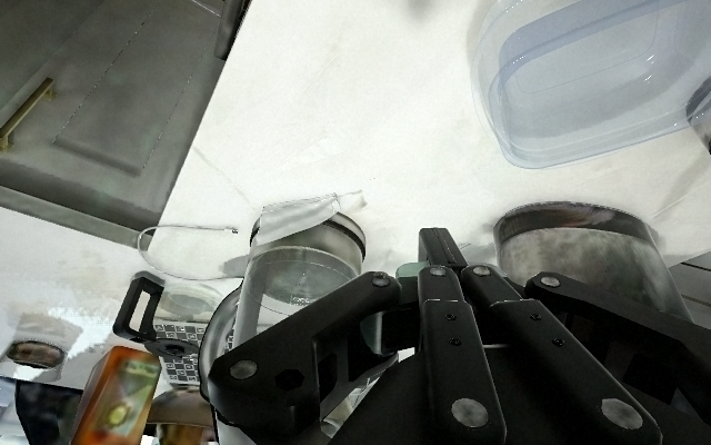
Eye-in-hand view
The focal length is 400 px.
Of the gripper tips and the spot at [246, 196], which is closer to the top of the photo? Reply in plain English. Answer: The spot at [246, 196] is closer to the top edge than the gripper tips.
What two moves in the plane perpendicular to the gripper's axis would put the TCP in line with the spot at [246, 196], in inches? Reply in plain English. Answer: Move the gripper 6.4 inches left and 2.9 inches down.
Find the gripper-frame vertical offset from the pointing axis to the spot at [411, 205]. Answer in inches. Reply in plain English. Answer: In the gripper's frame, the vertical correction needed to align with the spot at [411, 205] is 3.3 inches down.
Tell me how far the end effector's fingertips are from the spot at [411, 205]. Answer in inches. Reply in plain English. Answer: 12.7 inches, roughly.
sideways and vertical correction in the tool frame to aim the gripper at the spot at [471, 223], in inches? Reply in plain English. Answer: The in-plane displacement from the gripper axis to the spot at [471, 223] amounts to 4.6 inches right and 4.4 inches down.
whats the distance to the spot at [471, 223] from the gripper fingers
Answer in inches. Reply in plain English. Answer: 14.2 inches.
